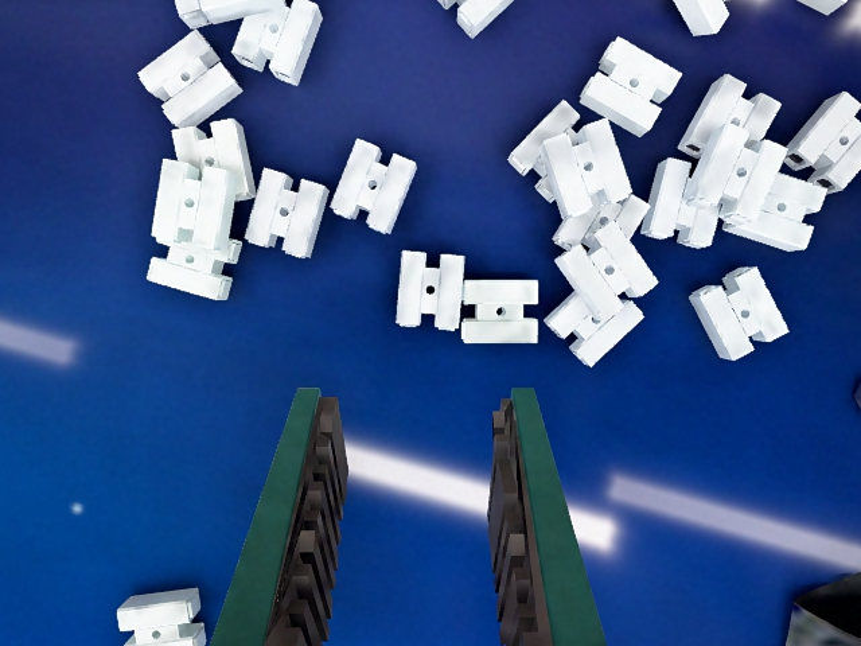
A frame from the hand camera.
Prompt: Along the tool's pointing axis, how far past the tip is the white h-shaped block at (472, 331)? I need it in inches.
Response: 1.8 inches

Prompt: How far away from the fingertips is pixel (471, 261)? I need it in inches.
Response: 2.6 inches

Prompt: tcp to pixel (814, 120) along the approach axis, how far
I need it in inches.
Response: 3.3 inches

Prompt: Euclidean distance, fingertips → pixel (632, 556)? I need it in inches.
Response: 3.8 inches

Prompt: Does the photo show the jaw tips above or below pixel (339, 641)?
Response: Above

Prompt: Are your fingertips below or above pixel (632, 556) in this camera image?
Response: Above

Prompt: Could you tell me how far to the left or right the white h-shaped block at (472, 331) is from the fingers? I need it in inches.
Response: Right 0.6 inches

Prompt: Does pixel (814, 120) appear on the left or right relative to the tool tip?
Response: Right

